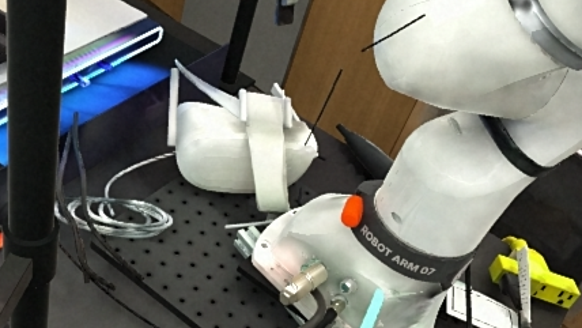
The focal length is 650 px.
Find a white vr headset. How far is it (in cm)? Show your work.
Position in the image: (222, 158)
Edge pixels: (168, 124), (314, 157)
Apparent size = sqrt((314 - 168)^2 + (157 - 124)^2) = 150 px
True size: about 19.9 cm
Distance from the camera = focal length * true size / apparent size = 650 * 19.9 / 150 = 86.2 cm
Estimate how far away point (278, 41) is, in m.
2.157
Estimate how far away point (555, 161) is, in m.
0.546
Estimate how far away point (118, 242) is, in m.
0.777
